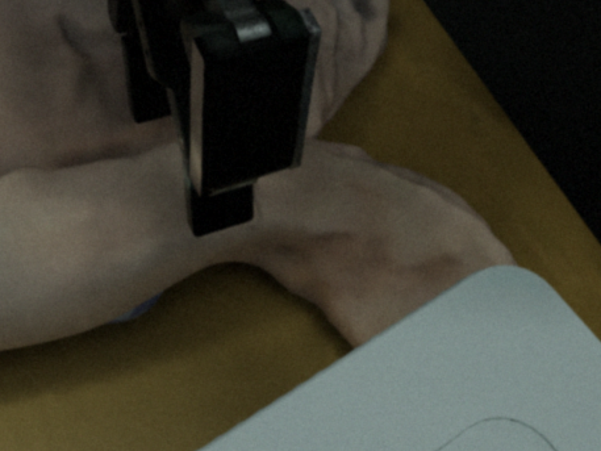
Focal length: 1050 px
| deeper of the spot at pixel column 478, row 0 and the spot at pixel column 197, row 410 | the spot at pixel column 478, row 0 |
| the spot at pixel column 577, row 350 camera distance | 11.1 in |
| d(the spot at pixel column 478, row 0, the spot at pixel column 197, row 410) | 50.4 in |
